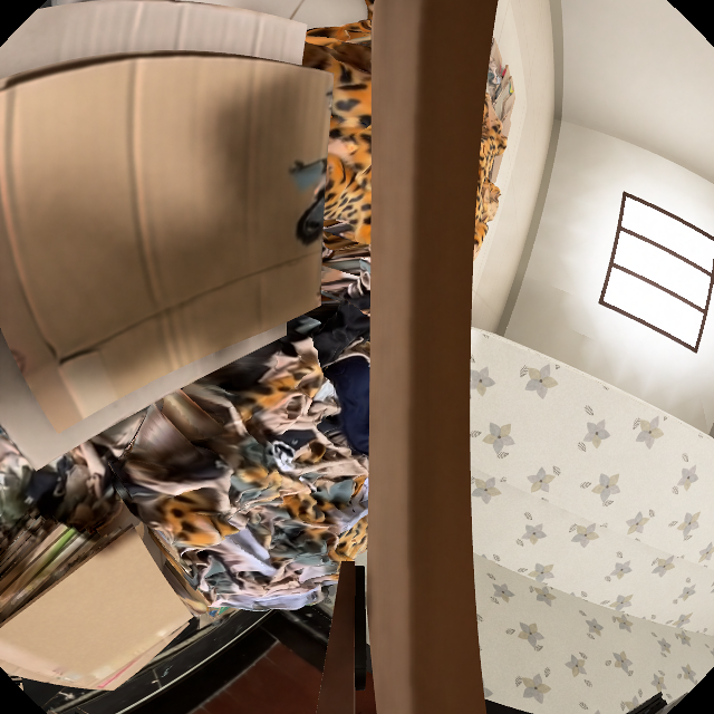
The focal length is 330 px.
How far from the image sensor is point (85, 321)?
0.126m

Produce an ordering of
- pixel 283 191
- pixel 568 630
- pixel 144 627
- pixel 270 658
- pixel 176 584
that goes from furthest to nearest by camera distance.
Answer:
pixel 568 630 > pixel 270 658 > pixel 176 584 > pixel 144 627 > pixel 283 191

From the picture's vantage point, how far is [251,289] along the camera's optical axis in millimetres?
210

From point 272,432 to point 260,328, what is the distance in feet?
0.315

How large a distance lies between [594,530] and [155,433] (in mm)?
1328

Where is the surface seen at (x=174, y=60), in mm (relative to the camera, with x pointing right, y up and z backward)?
(-86, 139, -90)

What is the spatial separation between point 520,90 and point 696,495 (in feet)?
5.656

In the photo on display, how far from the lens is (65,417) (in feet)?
0.435

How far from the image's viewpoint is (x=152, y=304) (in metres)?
0.156

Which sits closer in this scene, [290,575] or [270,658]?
[290,575]

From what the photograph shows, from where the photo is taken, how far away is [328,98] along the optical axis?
6.62 inches

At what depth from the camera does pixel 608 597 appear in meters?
0.779

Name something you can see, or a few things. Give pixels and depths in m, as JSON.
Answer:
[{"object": "leopard print offcut", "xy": [498, 126], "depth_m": 0.434}]

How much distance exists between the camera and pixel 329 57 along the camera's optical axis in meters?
0.191

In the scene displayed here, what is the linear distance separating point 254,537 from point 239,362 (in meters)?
0.177

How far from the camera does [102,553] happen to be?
0.173 meters

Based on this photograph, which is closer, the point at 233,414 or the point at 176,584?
the point at 233,414

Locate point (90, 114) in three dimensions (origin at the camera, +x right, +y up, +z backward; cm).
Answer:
(-11.5, 10.4, -7.8)
